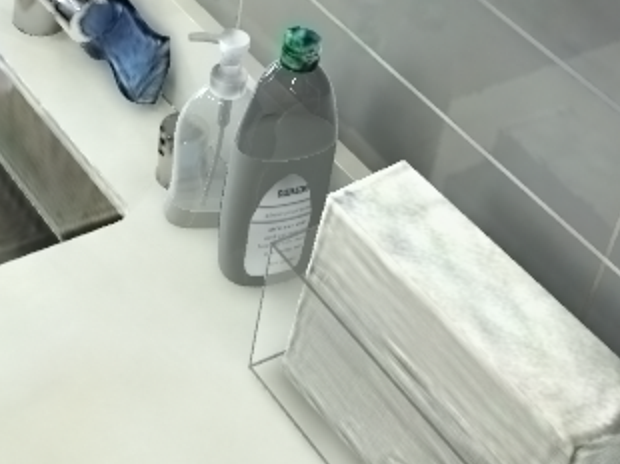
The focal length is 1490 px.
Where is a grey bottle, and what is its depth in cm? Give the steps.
Position in the image: (301, 135)
Opposite edges: (232, 148), (331, 168)
Size in the image = sqrt((331 - 232)^2 + (168 - 148)^2) = 101 px
Physical size ≈ 7.9 cm
Depth = focal length * physical size / size in the image = 1490 * 7.9 / 101 = 116.5 cm
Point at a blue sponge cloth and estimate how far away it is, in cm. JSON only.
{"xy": [149, 59], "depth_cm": 133.1}
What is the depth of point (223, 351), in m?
1.13
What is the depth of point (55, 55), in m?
1.40
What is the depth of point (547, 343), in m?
0.90
